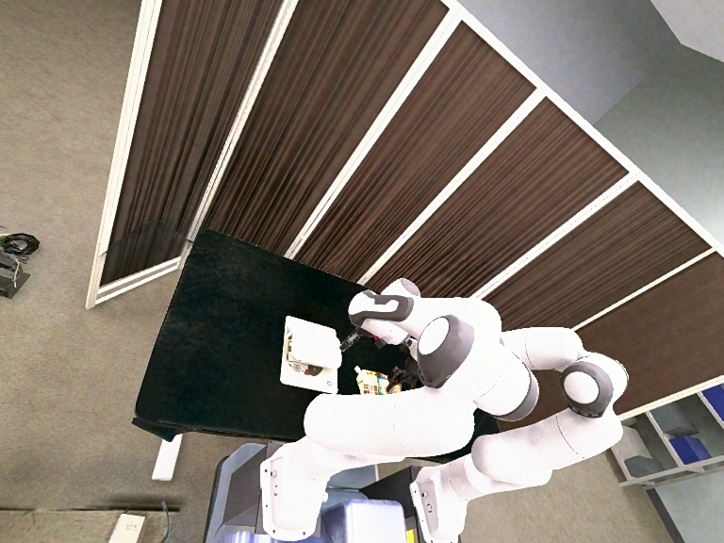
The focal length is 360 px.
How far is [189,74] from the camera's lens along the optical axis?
1098mm

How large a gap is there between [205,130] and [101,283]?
82.9 centimetres

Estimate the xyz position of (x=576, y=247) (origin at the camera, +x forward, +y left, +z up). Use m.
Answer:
(1.761, -1.053, 0.118)

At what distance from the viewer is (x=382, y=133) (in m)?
1.621

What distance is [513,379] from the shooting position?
1.811 ft

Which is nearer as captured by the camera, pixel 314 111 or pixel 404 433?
pixel 404 433

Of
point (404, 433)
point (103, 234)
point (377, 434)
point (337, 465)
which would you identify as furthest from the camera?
point (103, 234)

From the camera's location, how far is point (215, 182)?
5.377 ft

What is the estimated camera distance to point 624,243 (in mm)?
1710

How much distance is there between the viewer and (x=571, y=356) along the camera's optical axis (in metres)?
0.865

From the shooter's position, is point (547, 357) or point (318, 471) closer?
point (318, 471)

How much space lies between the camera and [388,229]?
2.104 m

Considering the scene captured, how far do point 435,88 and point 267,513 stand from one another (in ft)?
5.218

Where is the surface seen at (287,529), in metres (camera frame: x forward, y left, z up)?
(0.870, 0.179, -0.625)

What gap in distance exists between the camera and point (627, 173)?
1.537 meters

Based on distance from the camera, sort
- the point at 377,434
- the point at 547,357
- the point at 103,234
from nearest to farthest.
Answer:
1. the point at 377,434
2. the point at 547,357
3. the point at 103,234

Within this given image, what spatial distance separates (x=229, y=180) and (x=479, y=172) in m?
1.232

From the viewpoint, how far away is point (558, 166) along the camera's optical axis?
165.8 centimetres

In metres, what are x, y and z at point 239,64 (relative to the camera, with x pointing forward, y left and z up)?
(1.233, 0.419, 0.711)

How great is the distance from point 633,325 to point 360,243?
1.492 m

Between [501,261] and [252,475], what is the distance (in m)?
1.527

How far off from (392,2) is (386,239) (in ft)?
3.897
